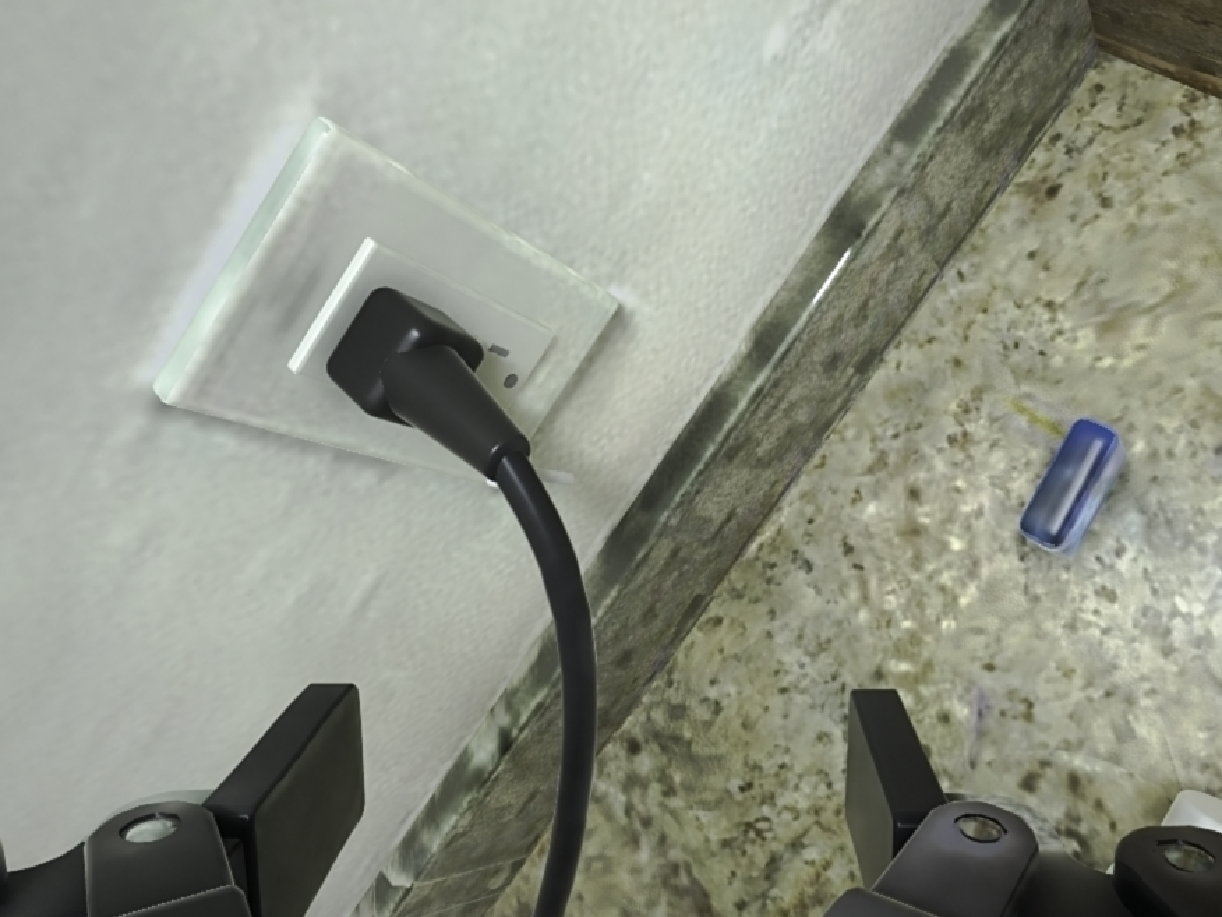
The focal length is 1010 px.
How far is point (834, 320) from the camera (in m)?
0.361
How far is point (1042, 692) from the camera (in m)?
0.360
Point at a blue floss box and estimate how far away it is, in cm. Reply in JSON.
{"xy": [1049, 519], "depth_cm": 33.1}
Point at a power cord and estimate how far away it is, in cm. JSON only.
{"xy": [581, 722], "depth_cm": 22.0}
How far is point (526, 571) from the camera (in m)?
0.341
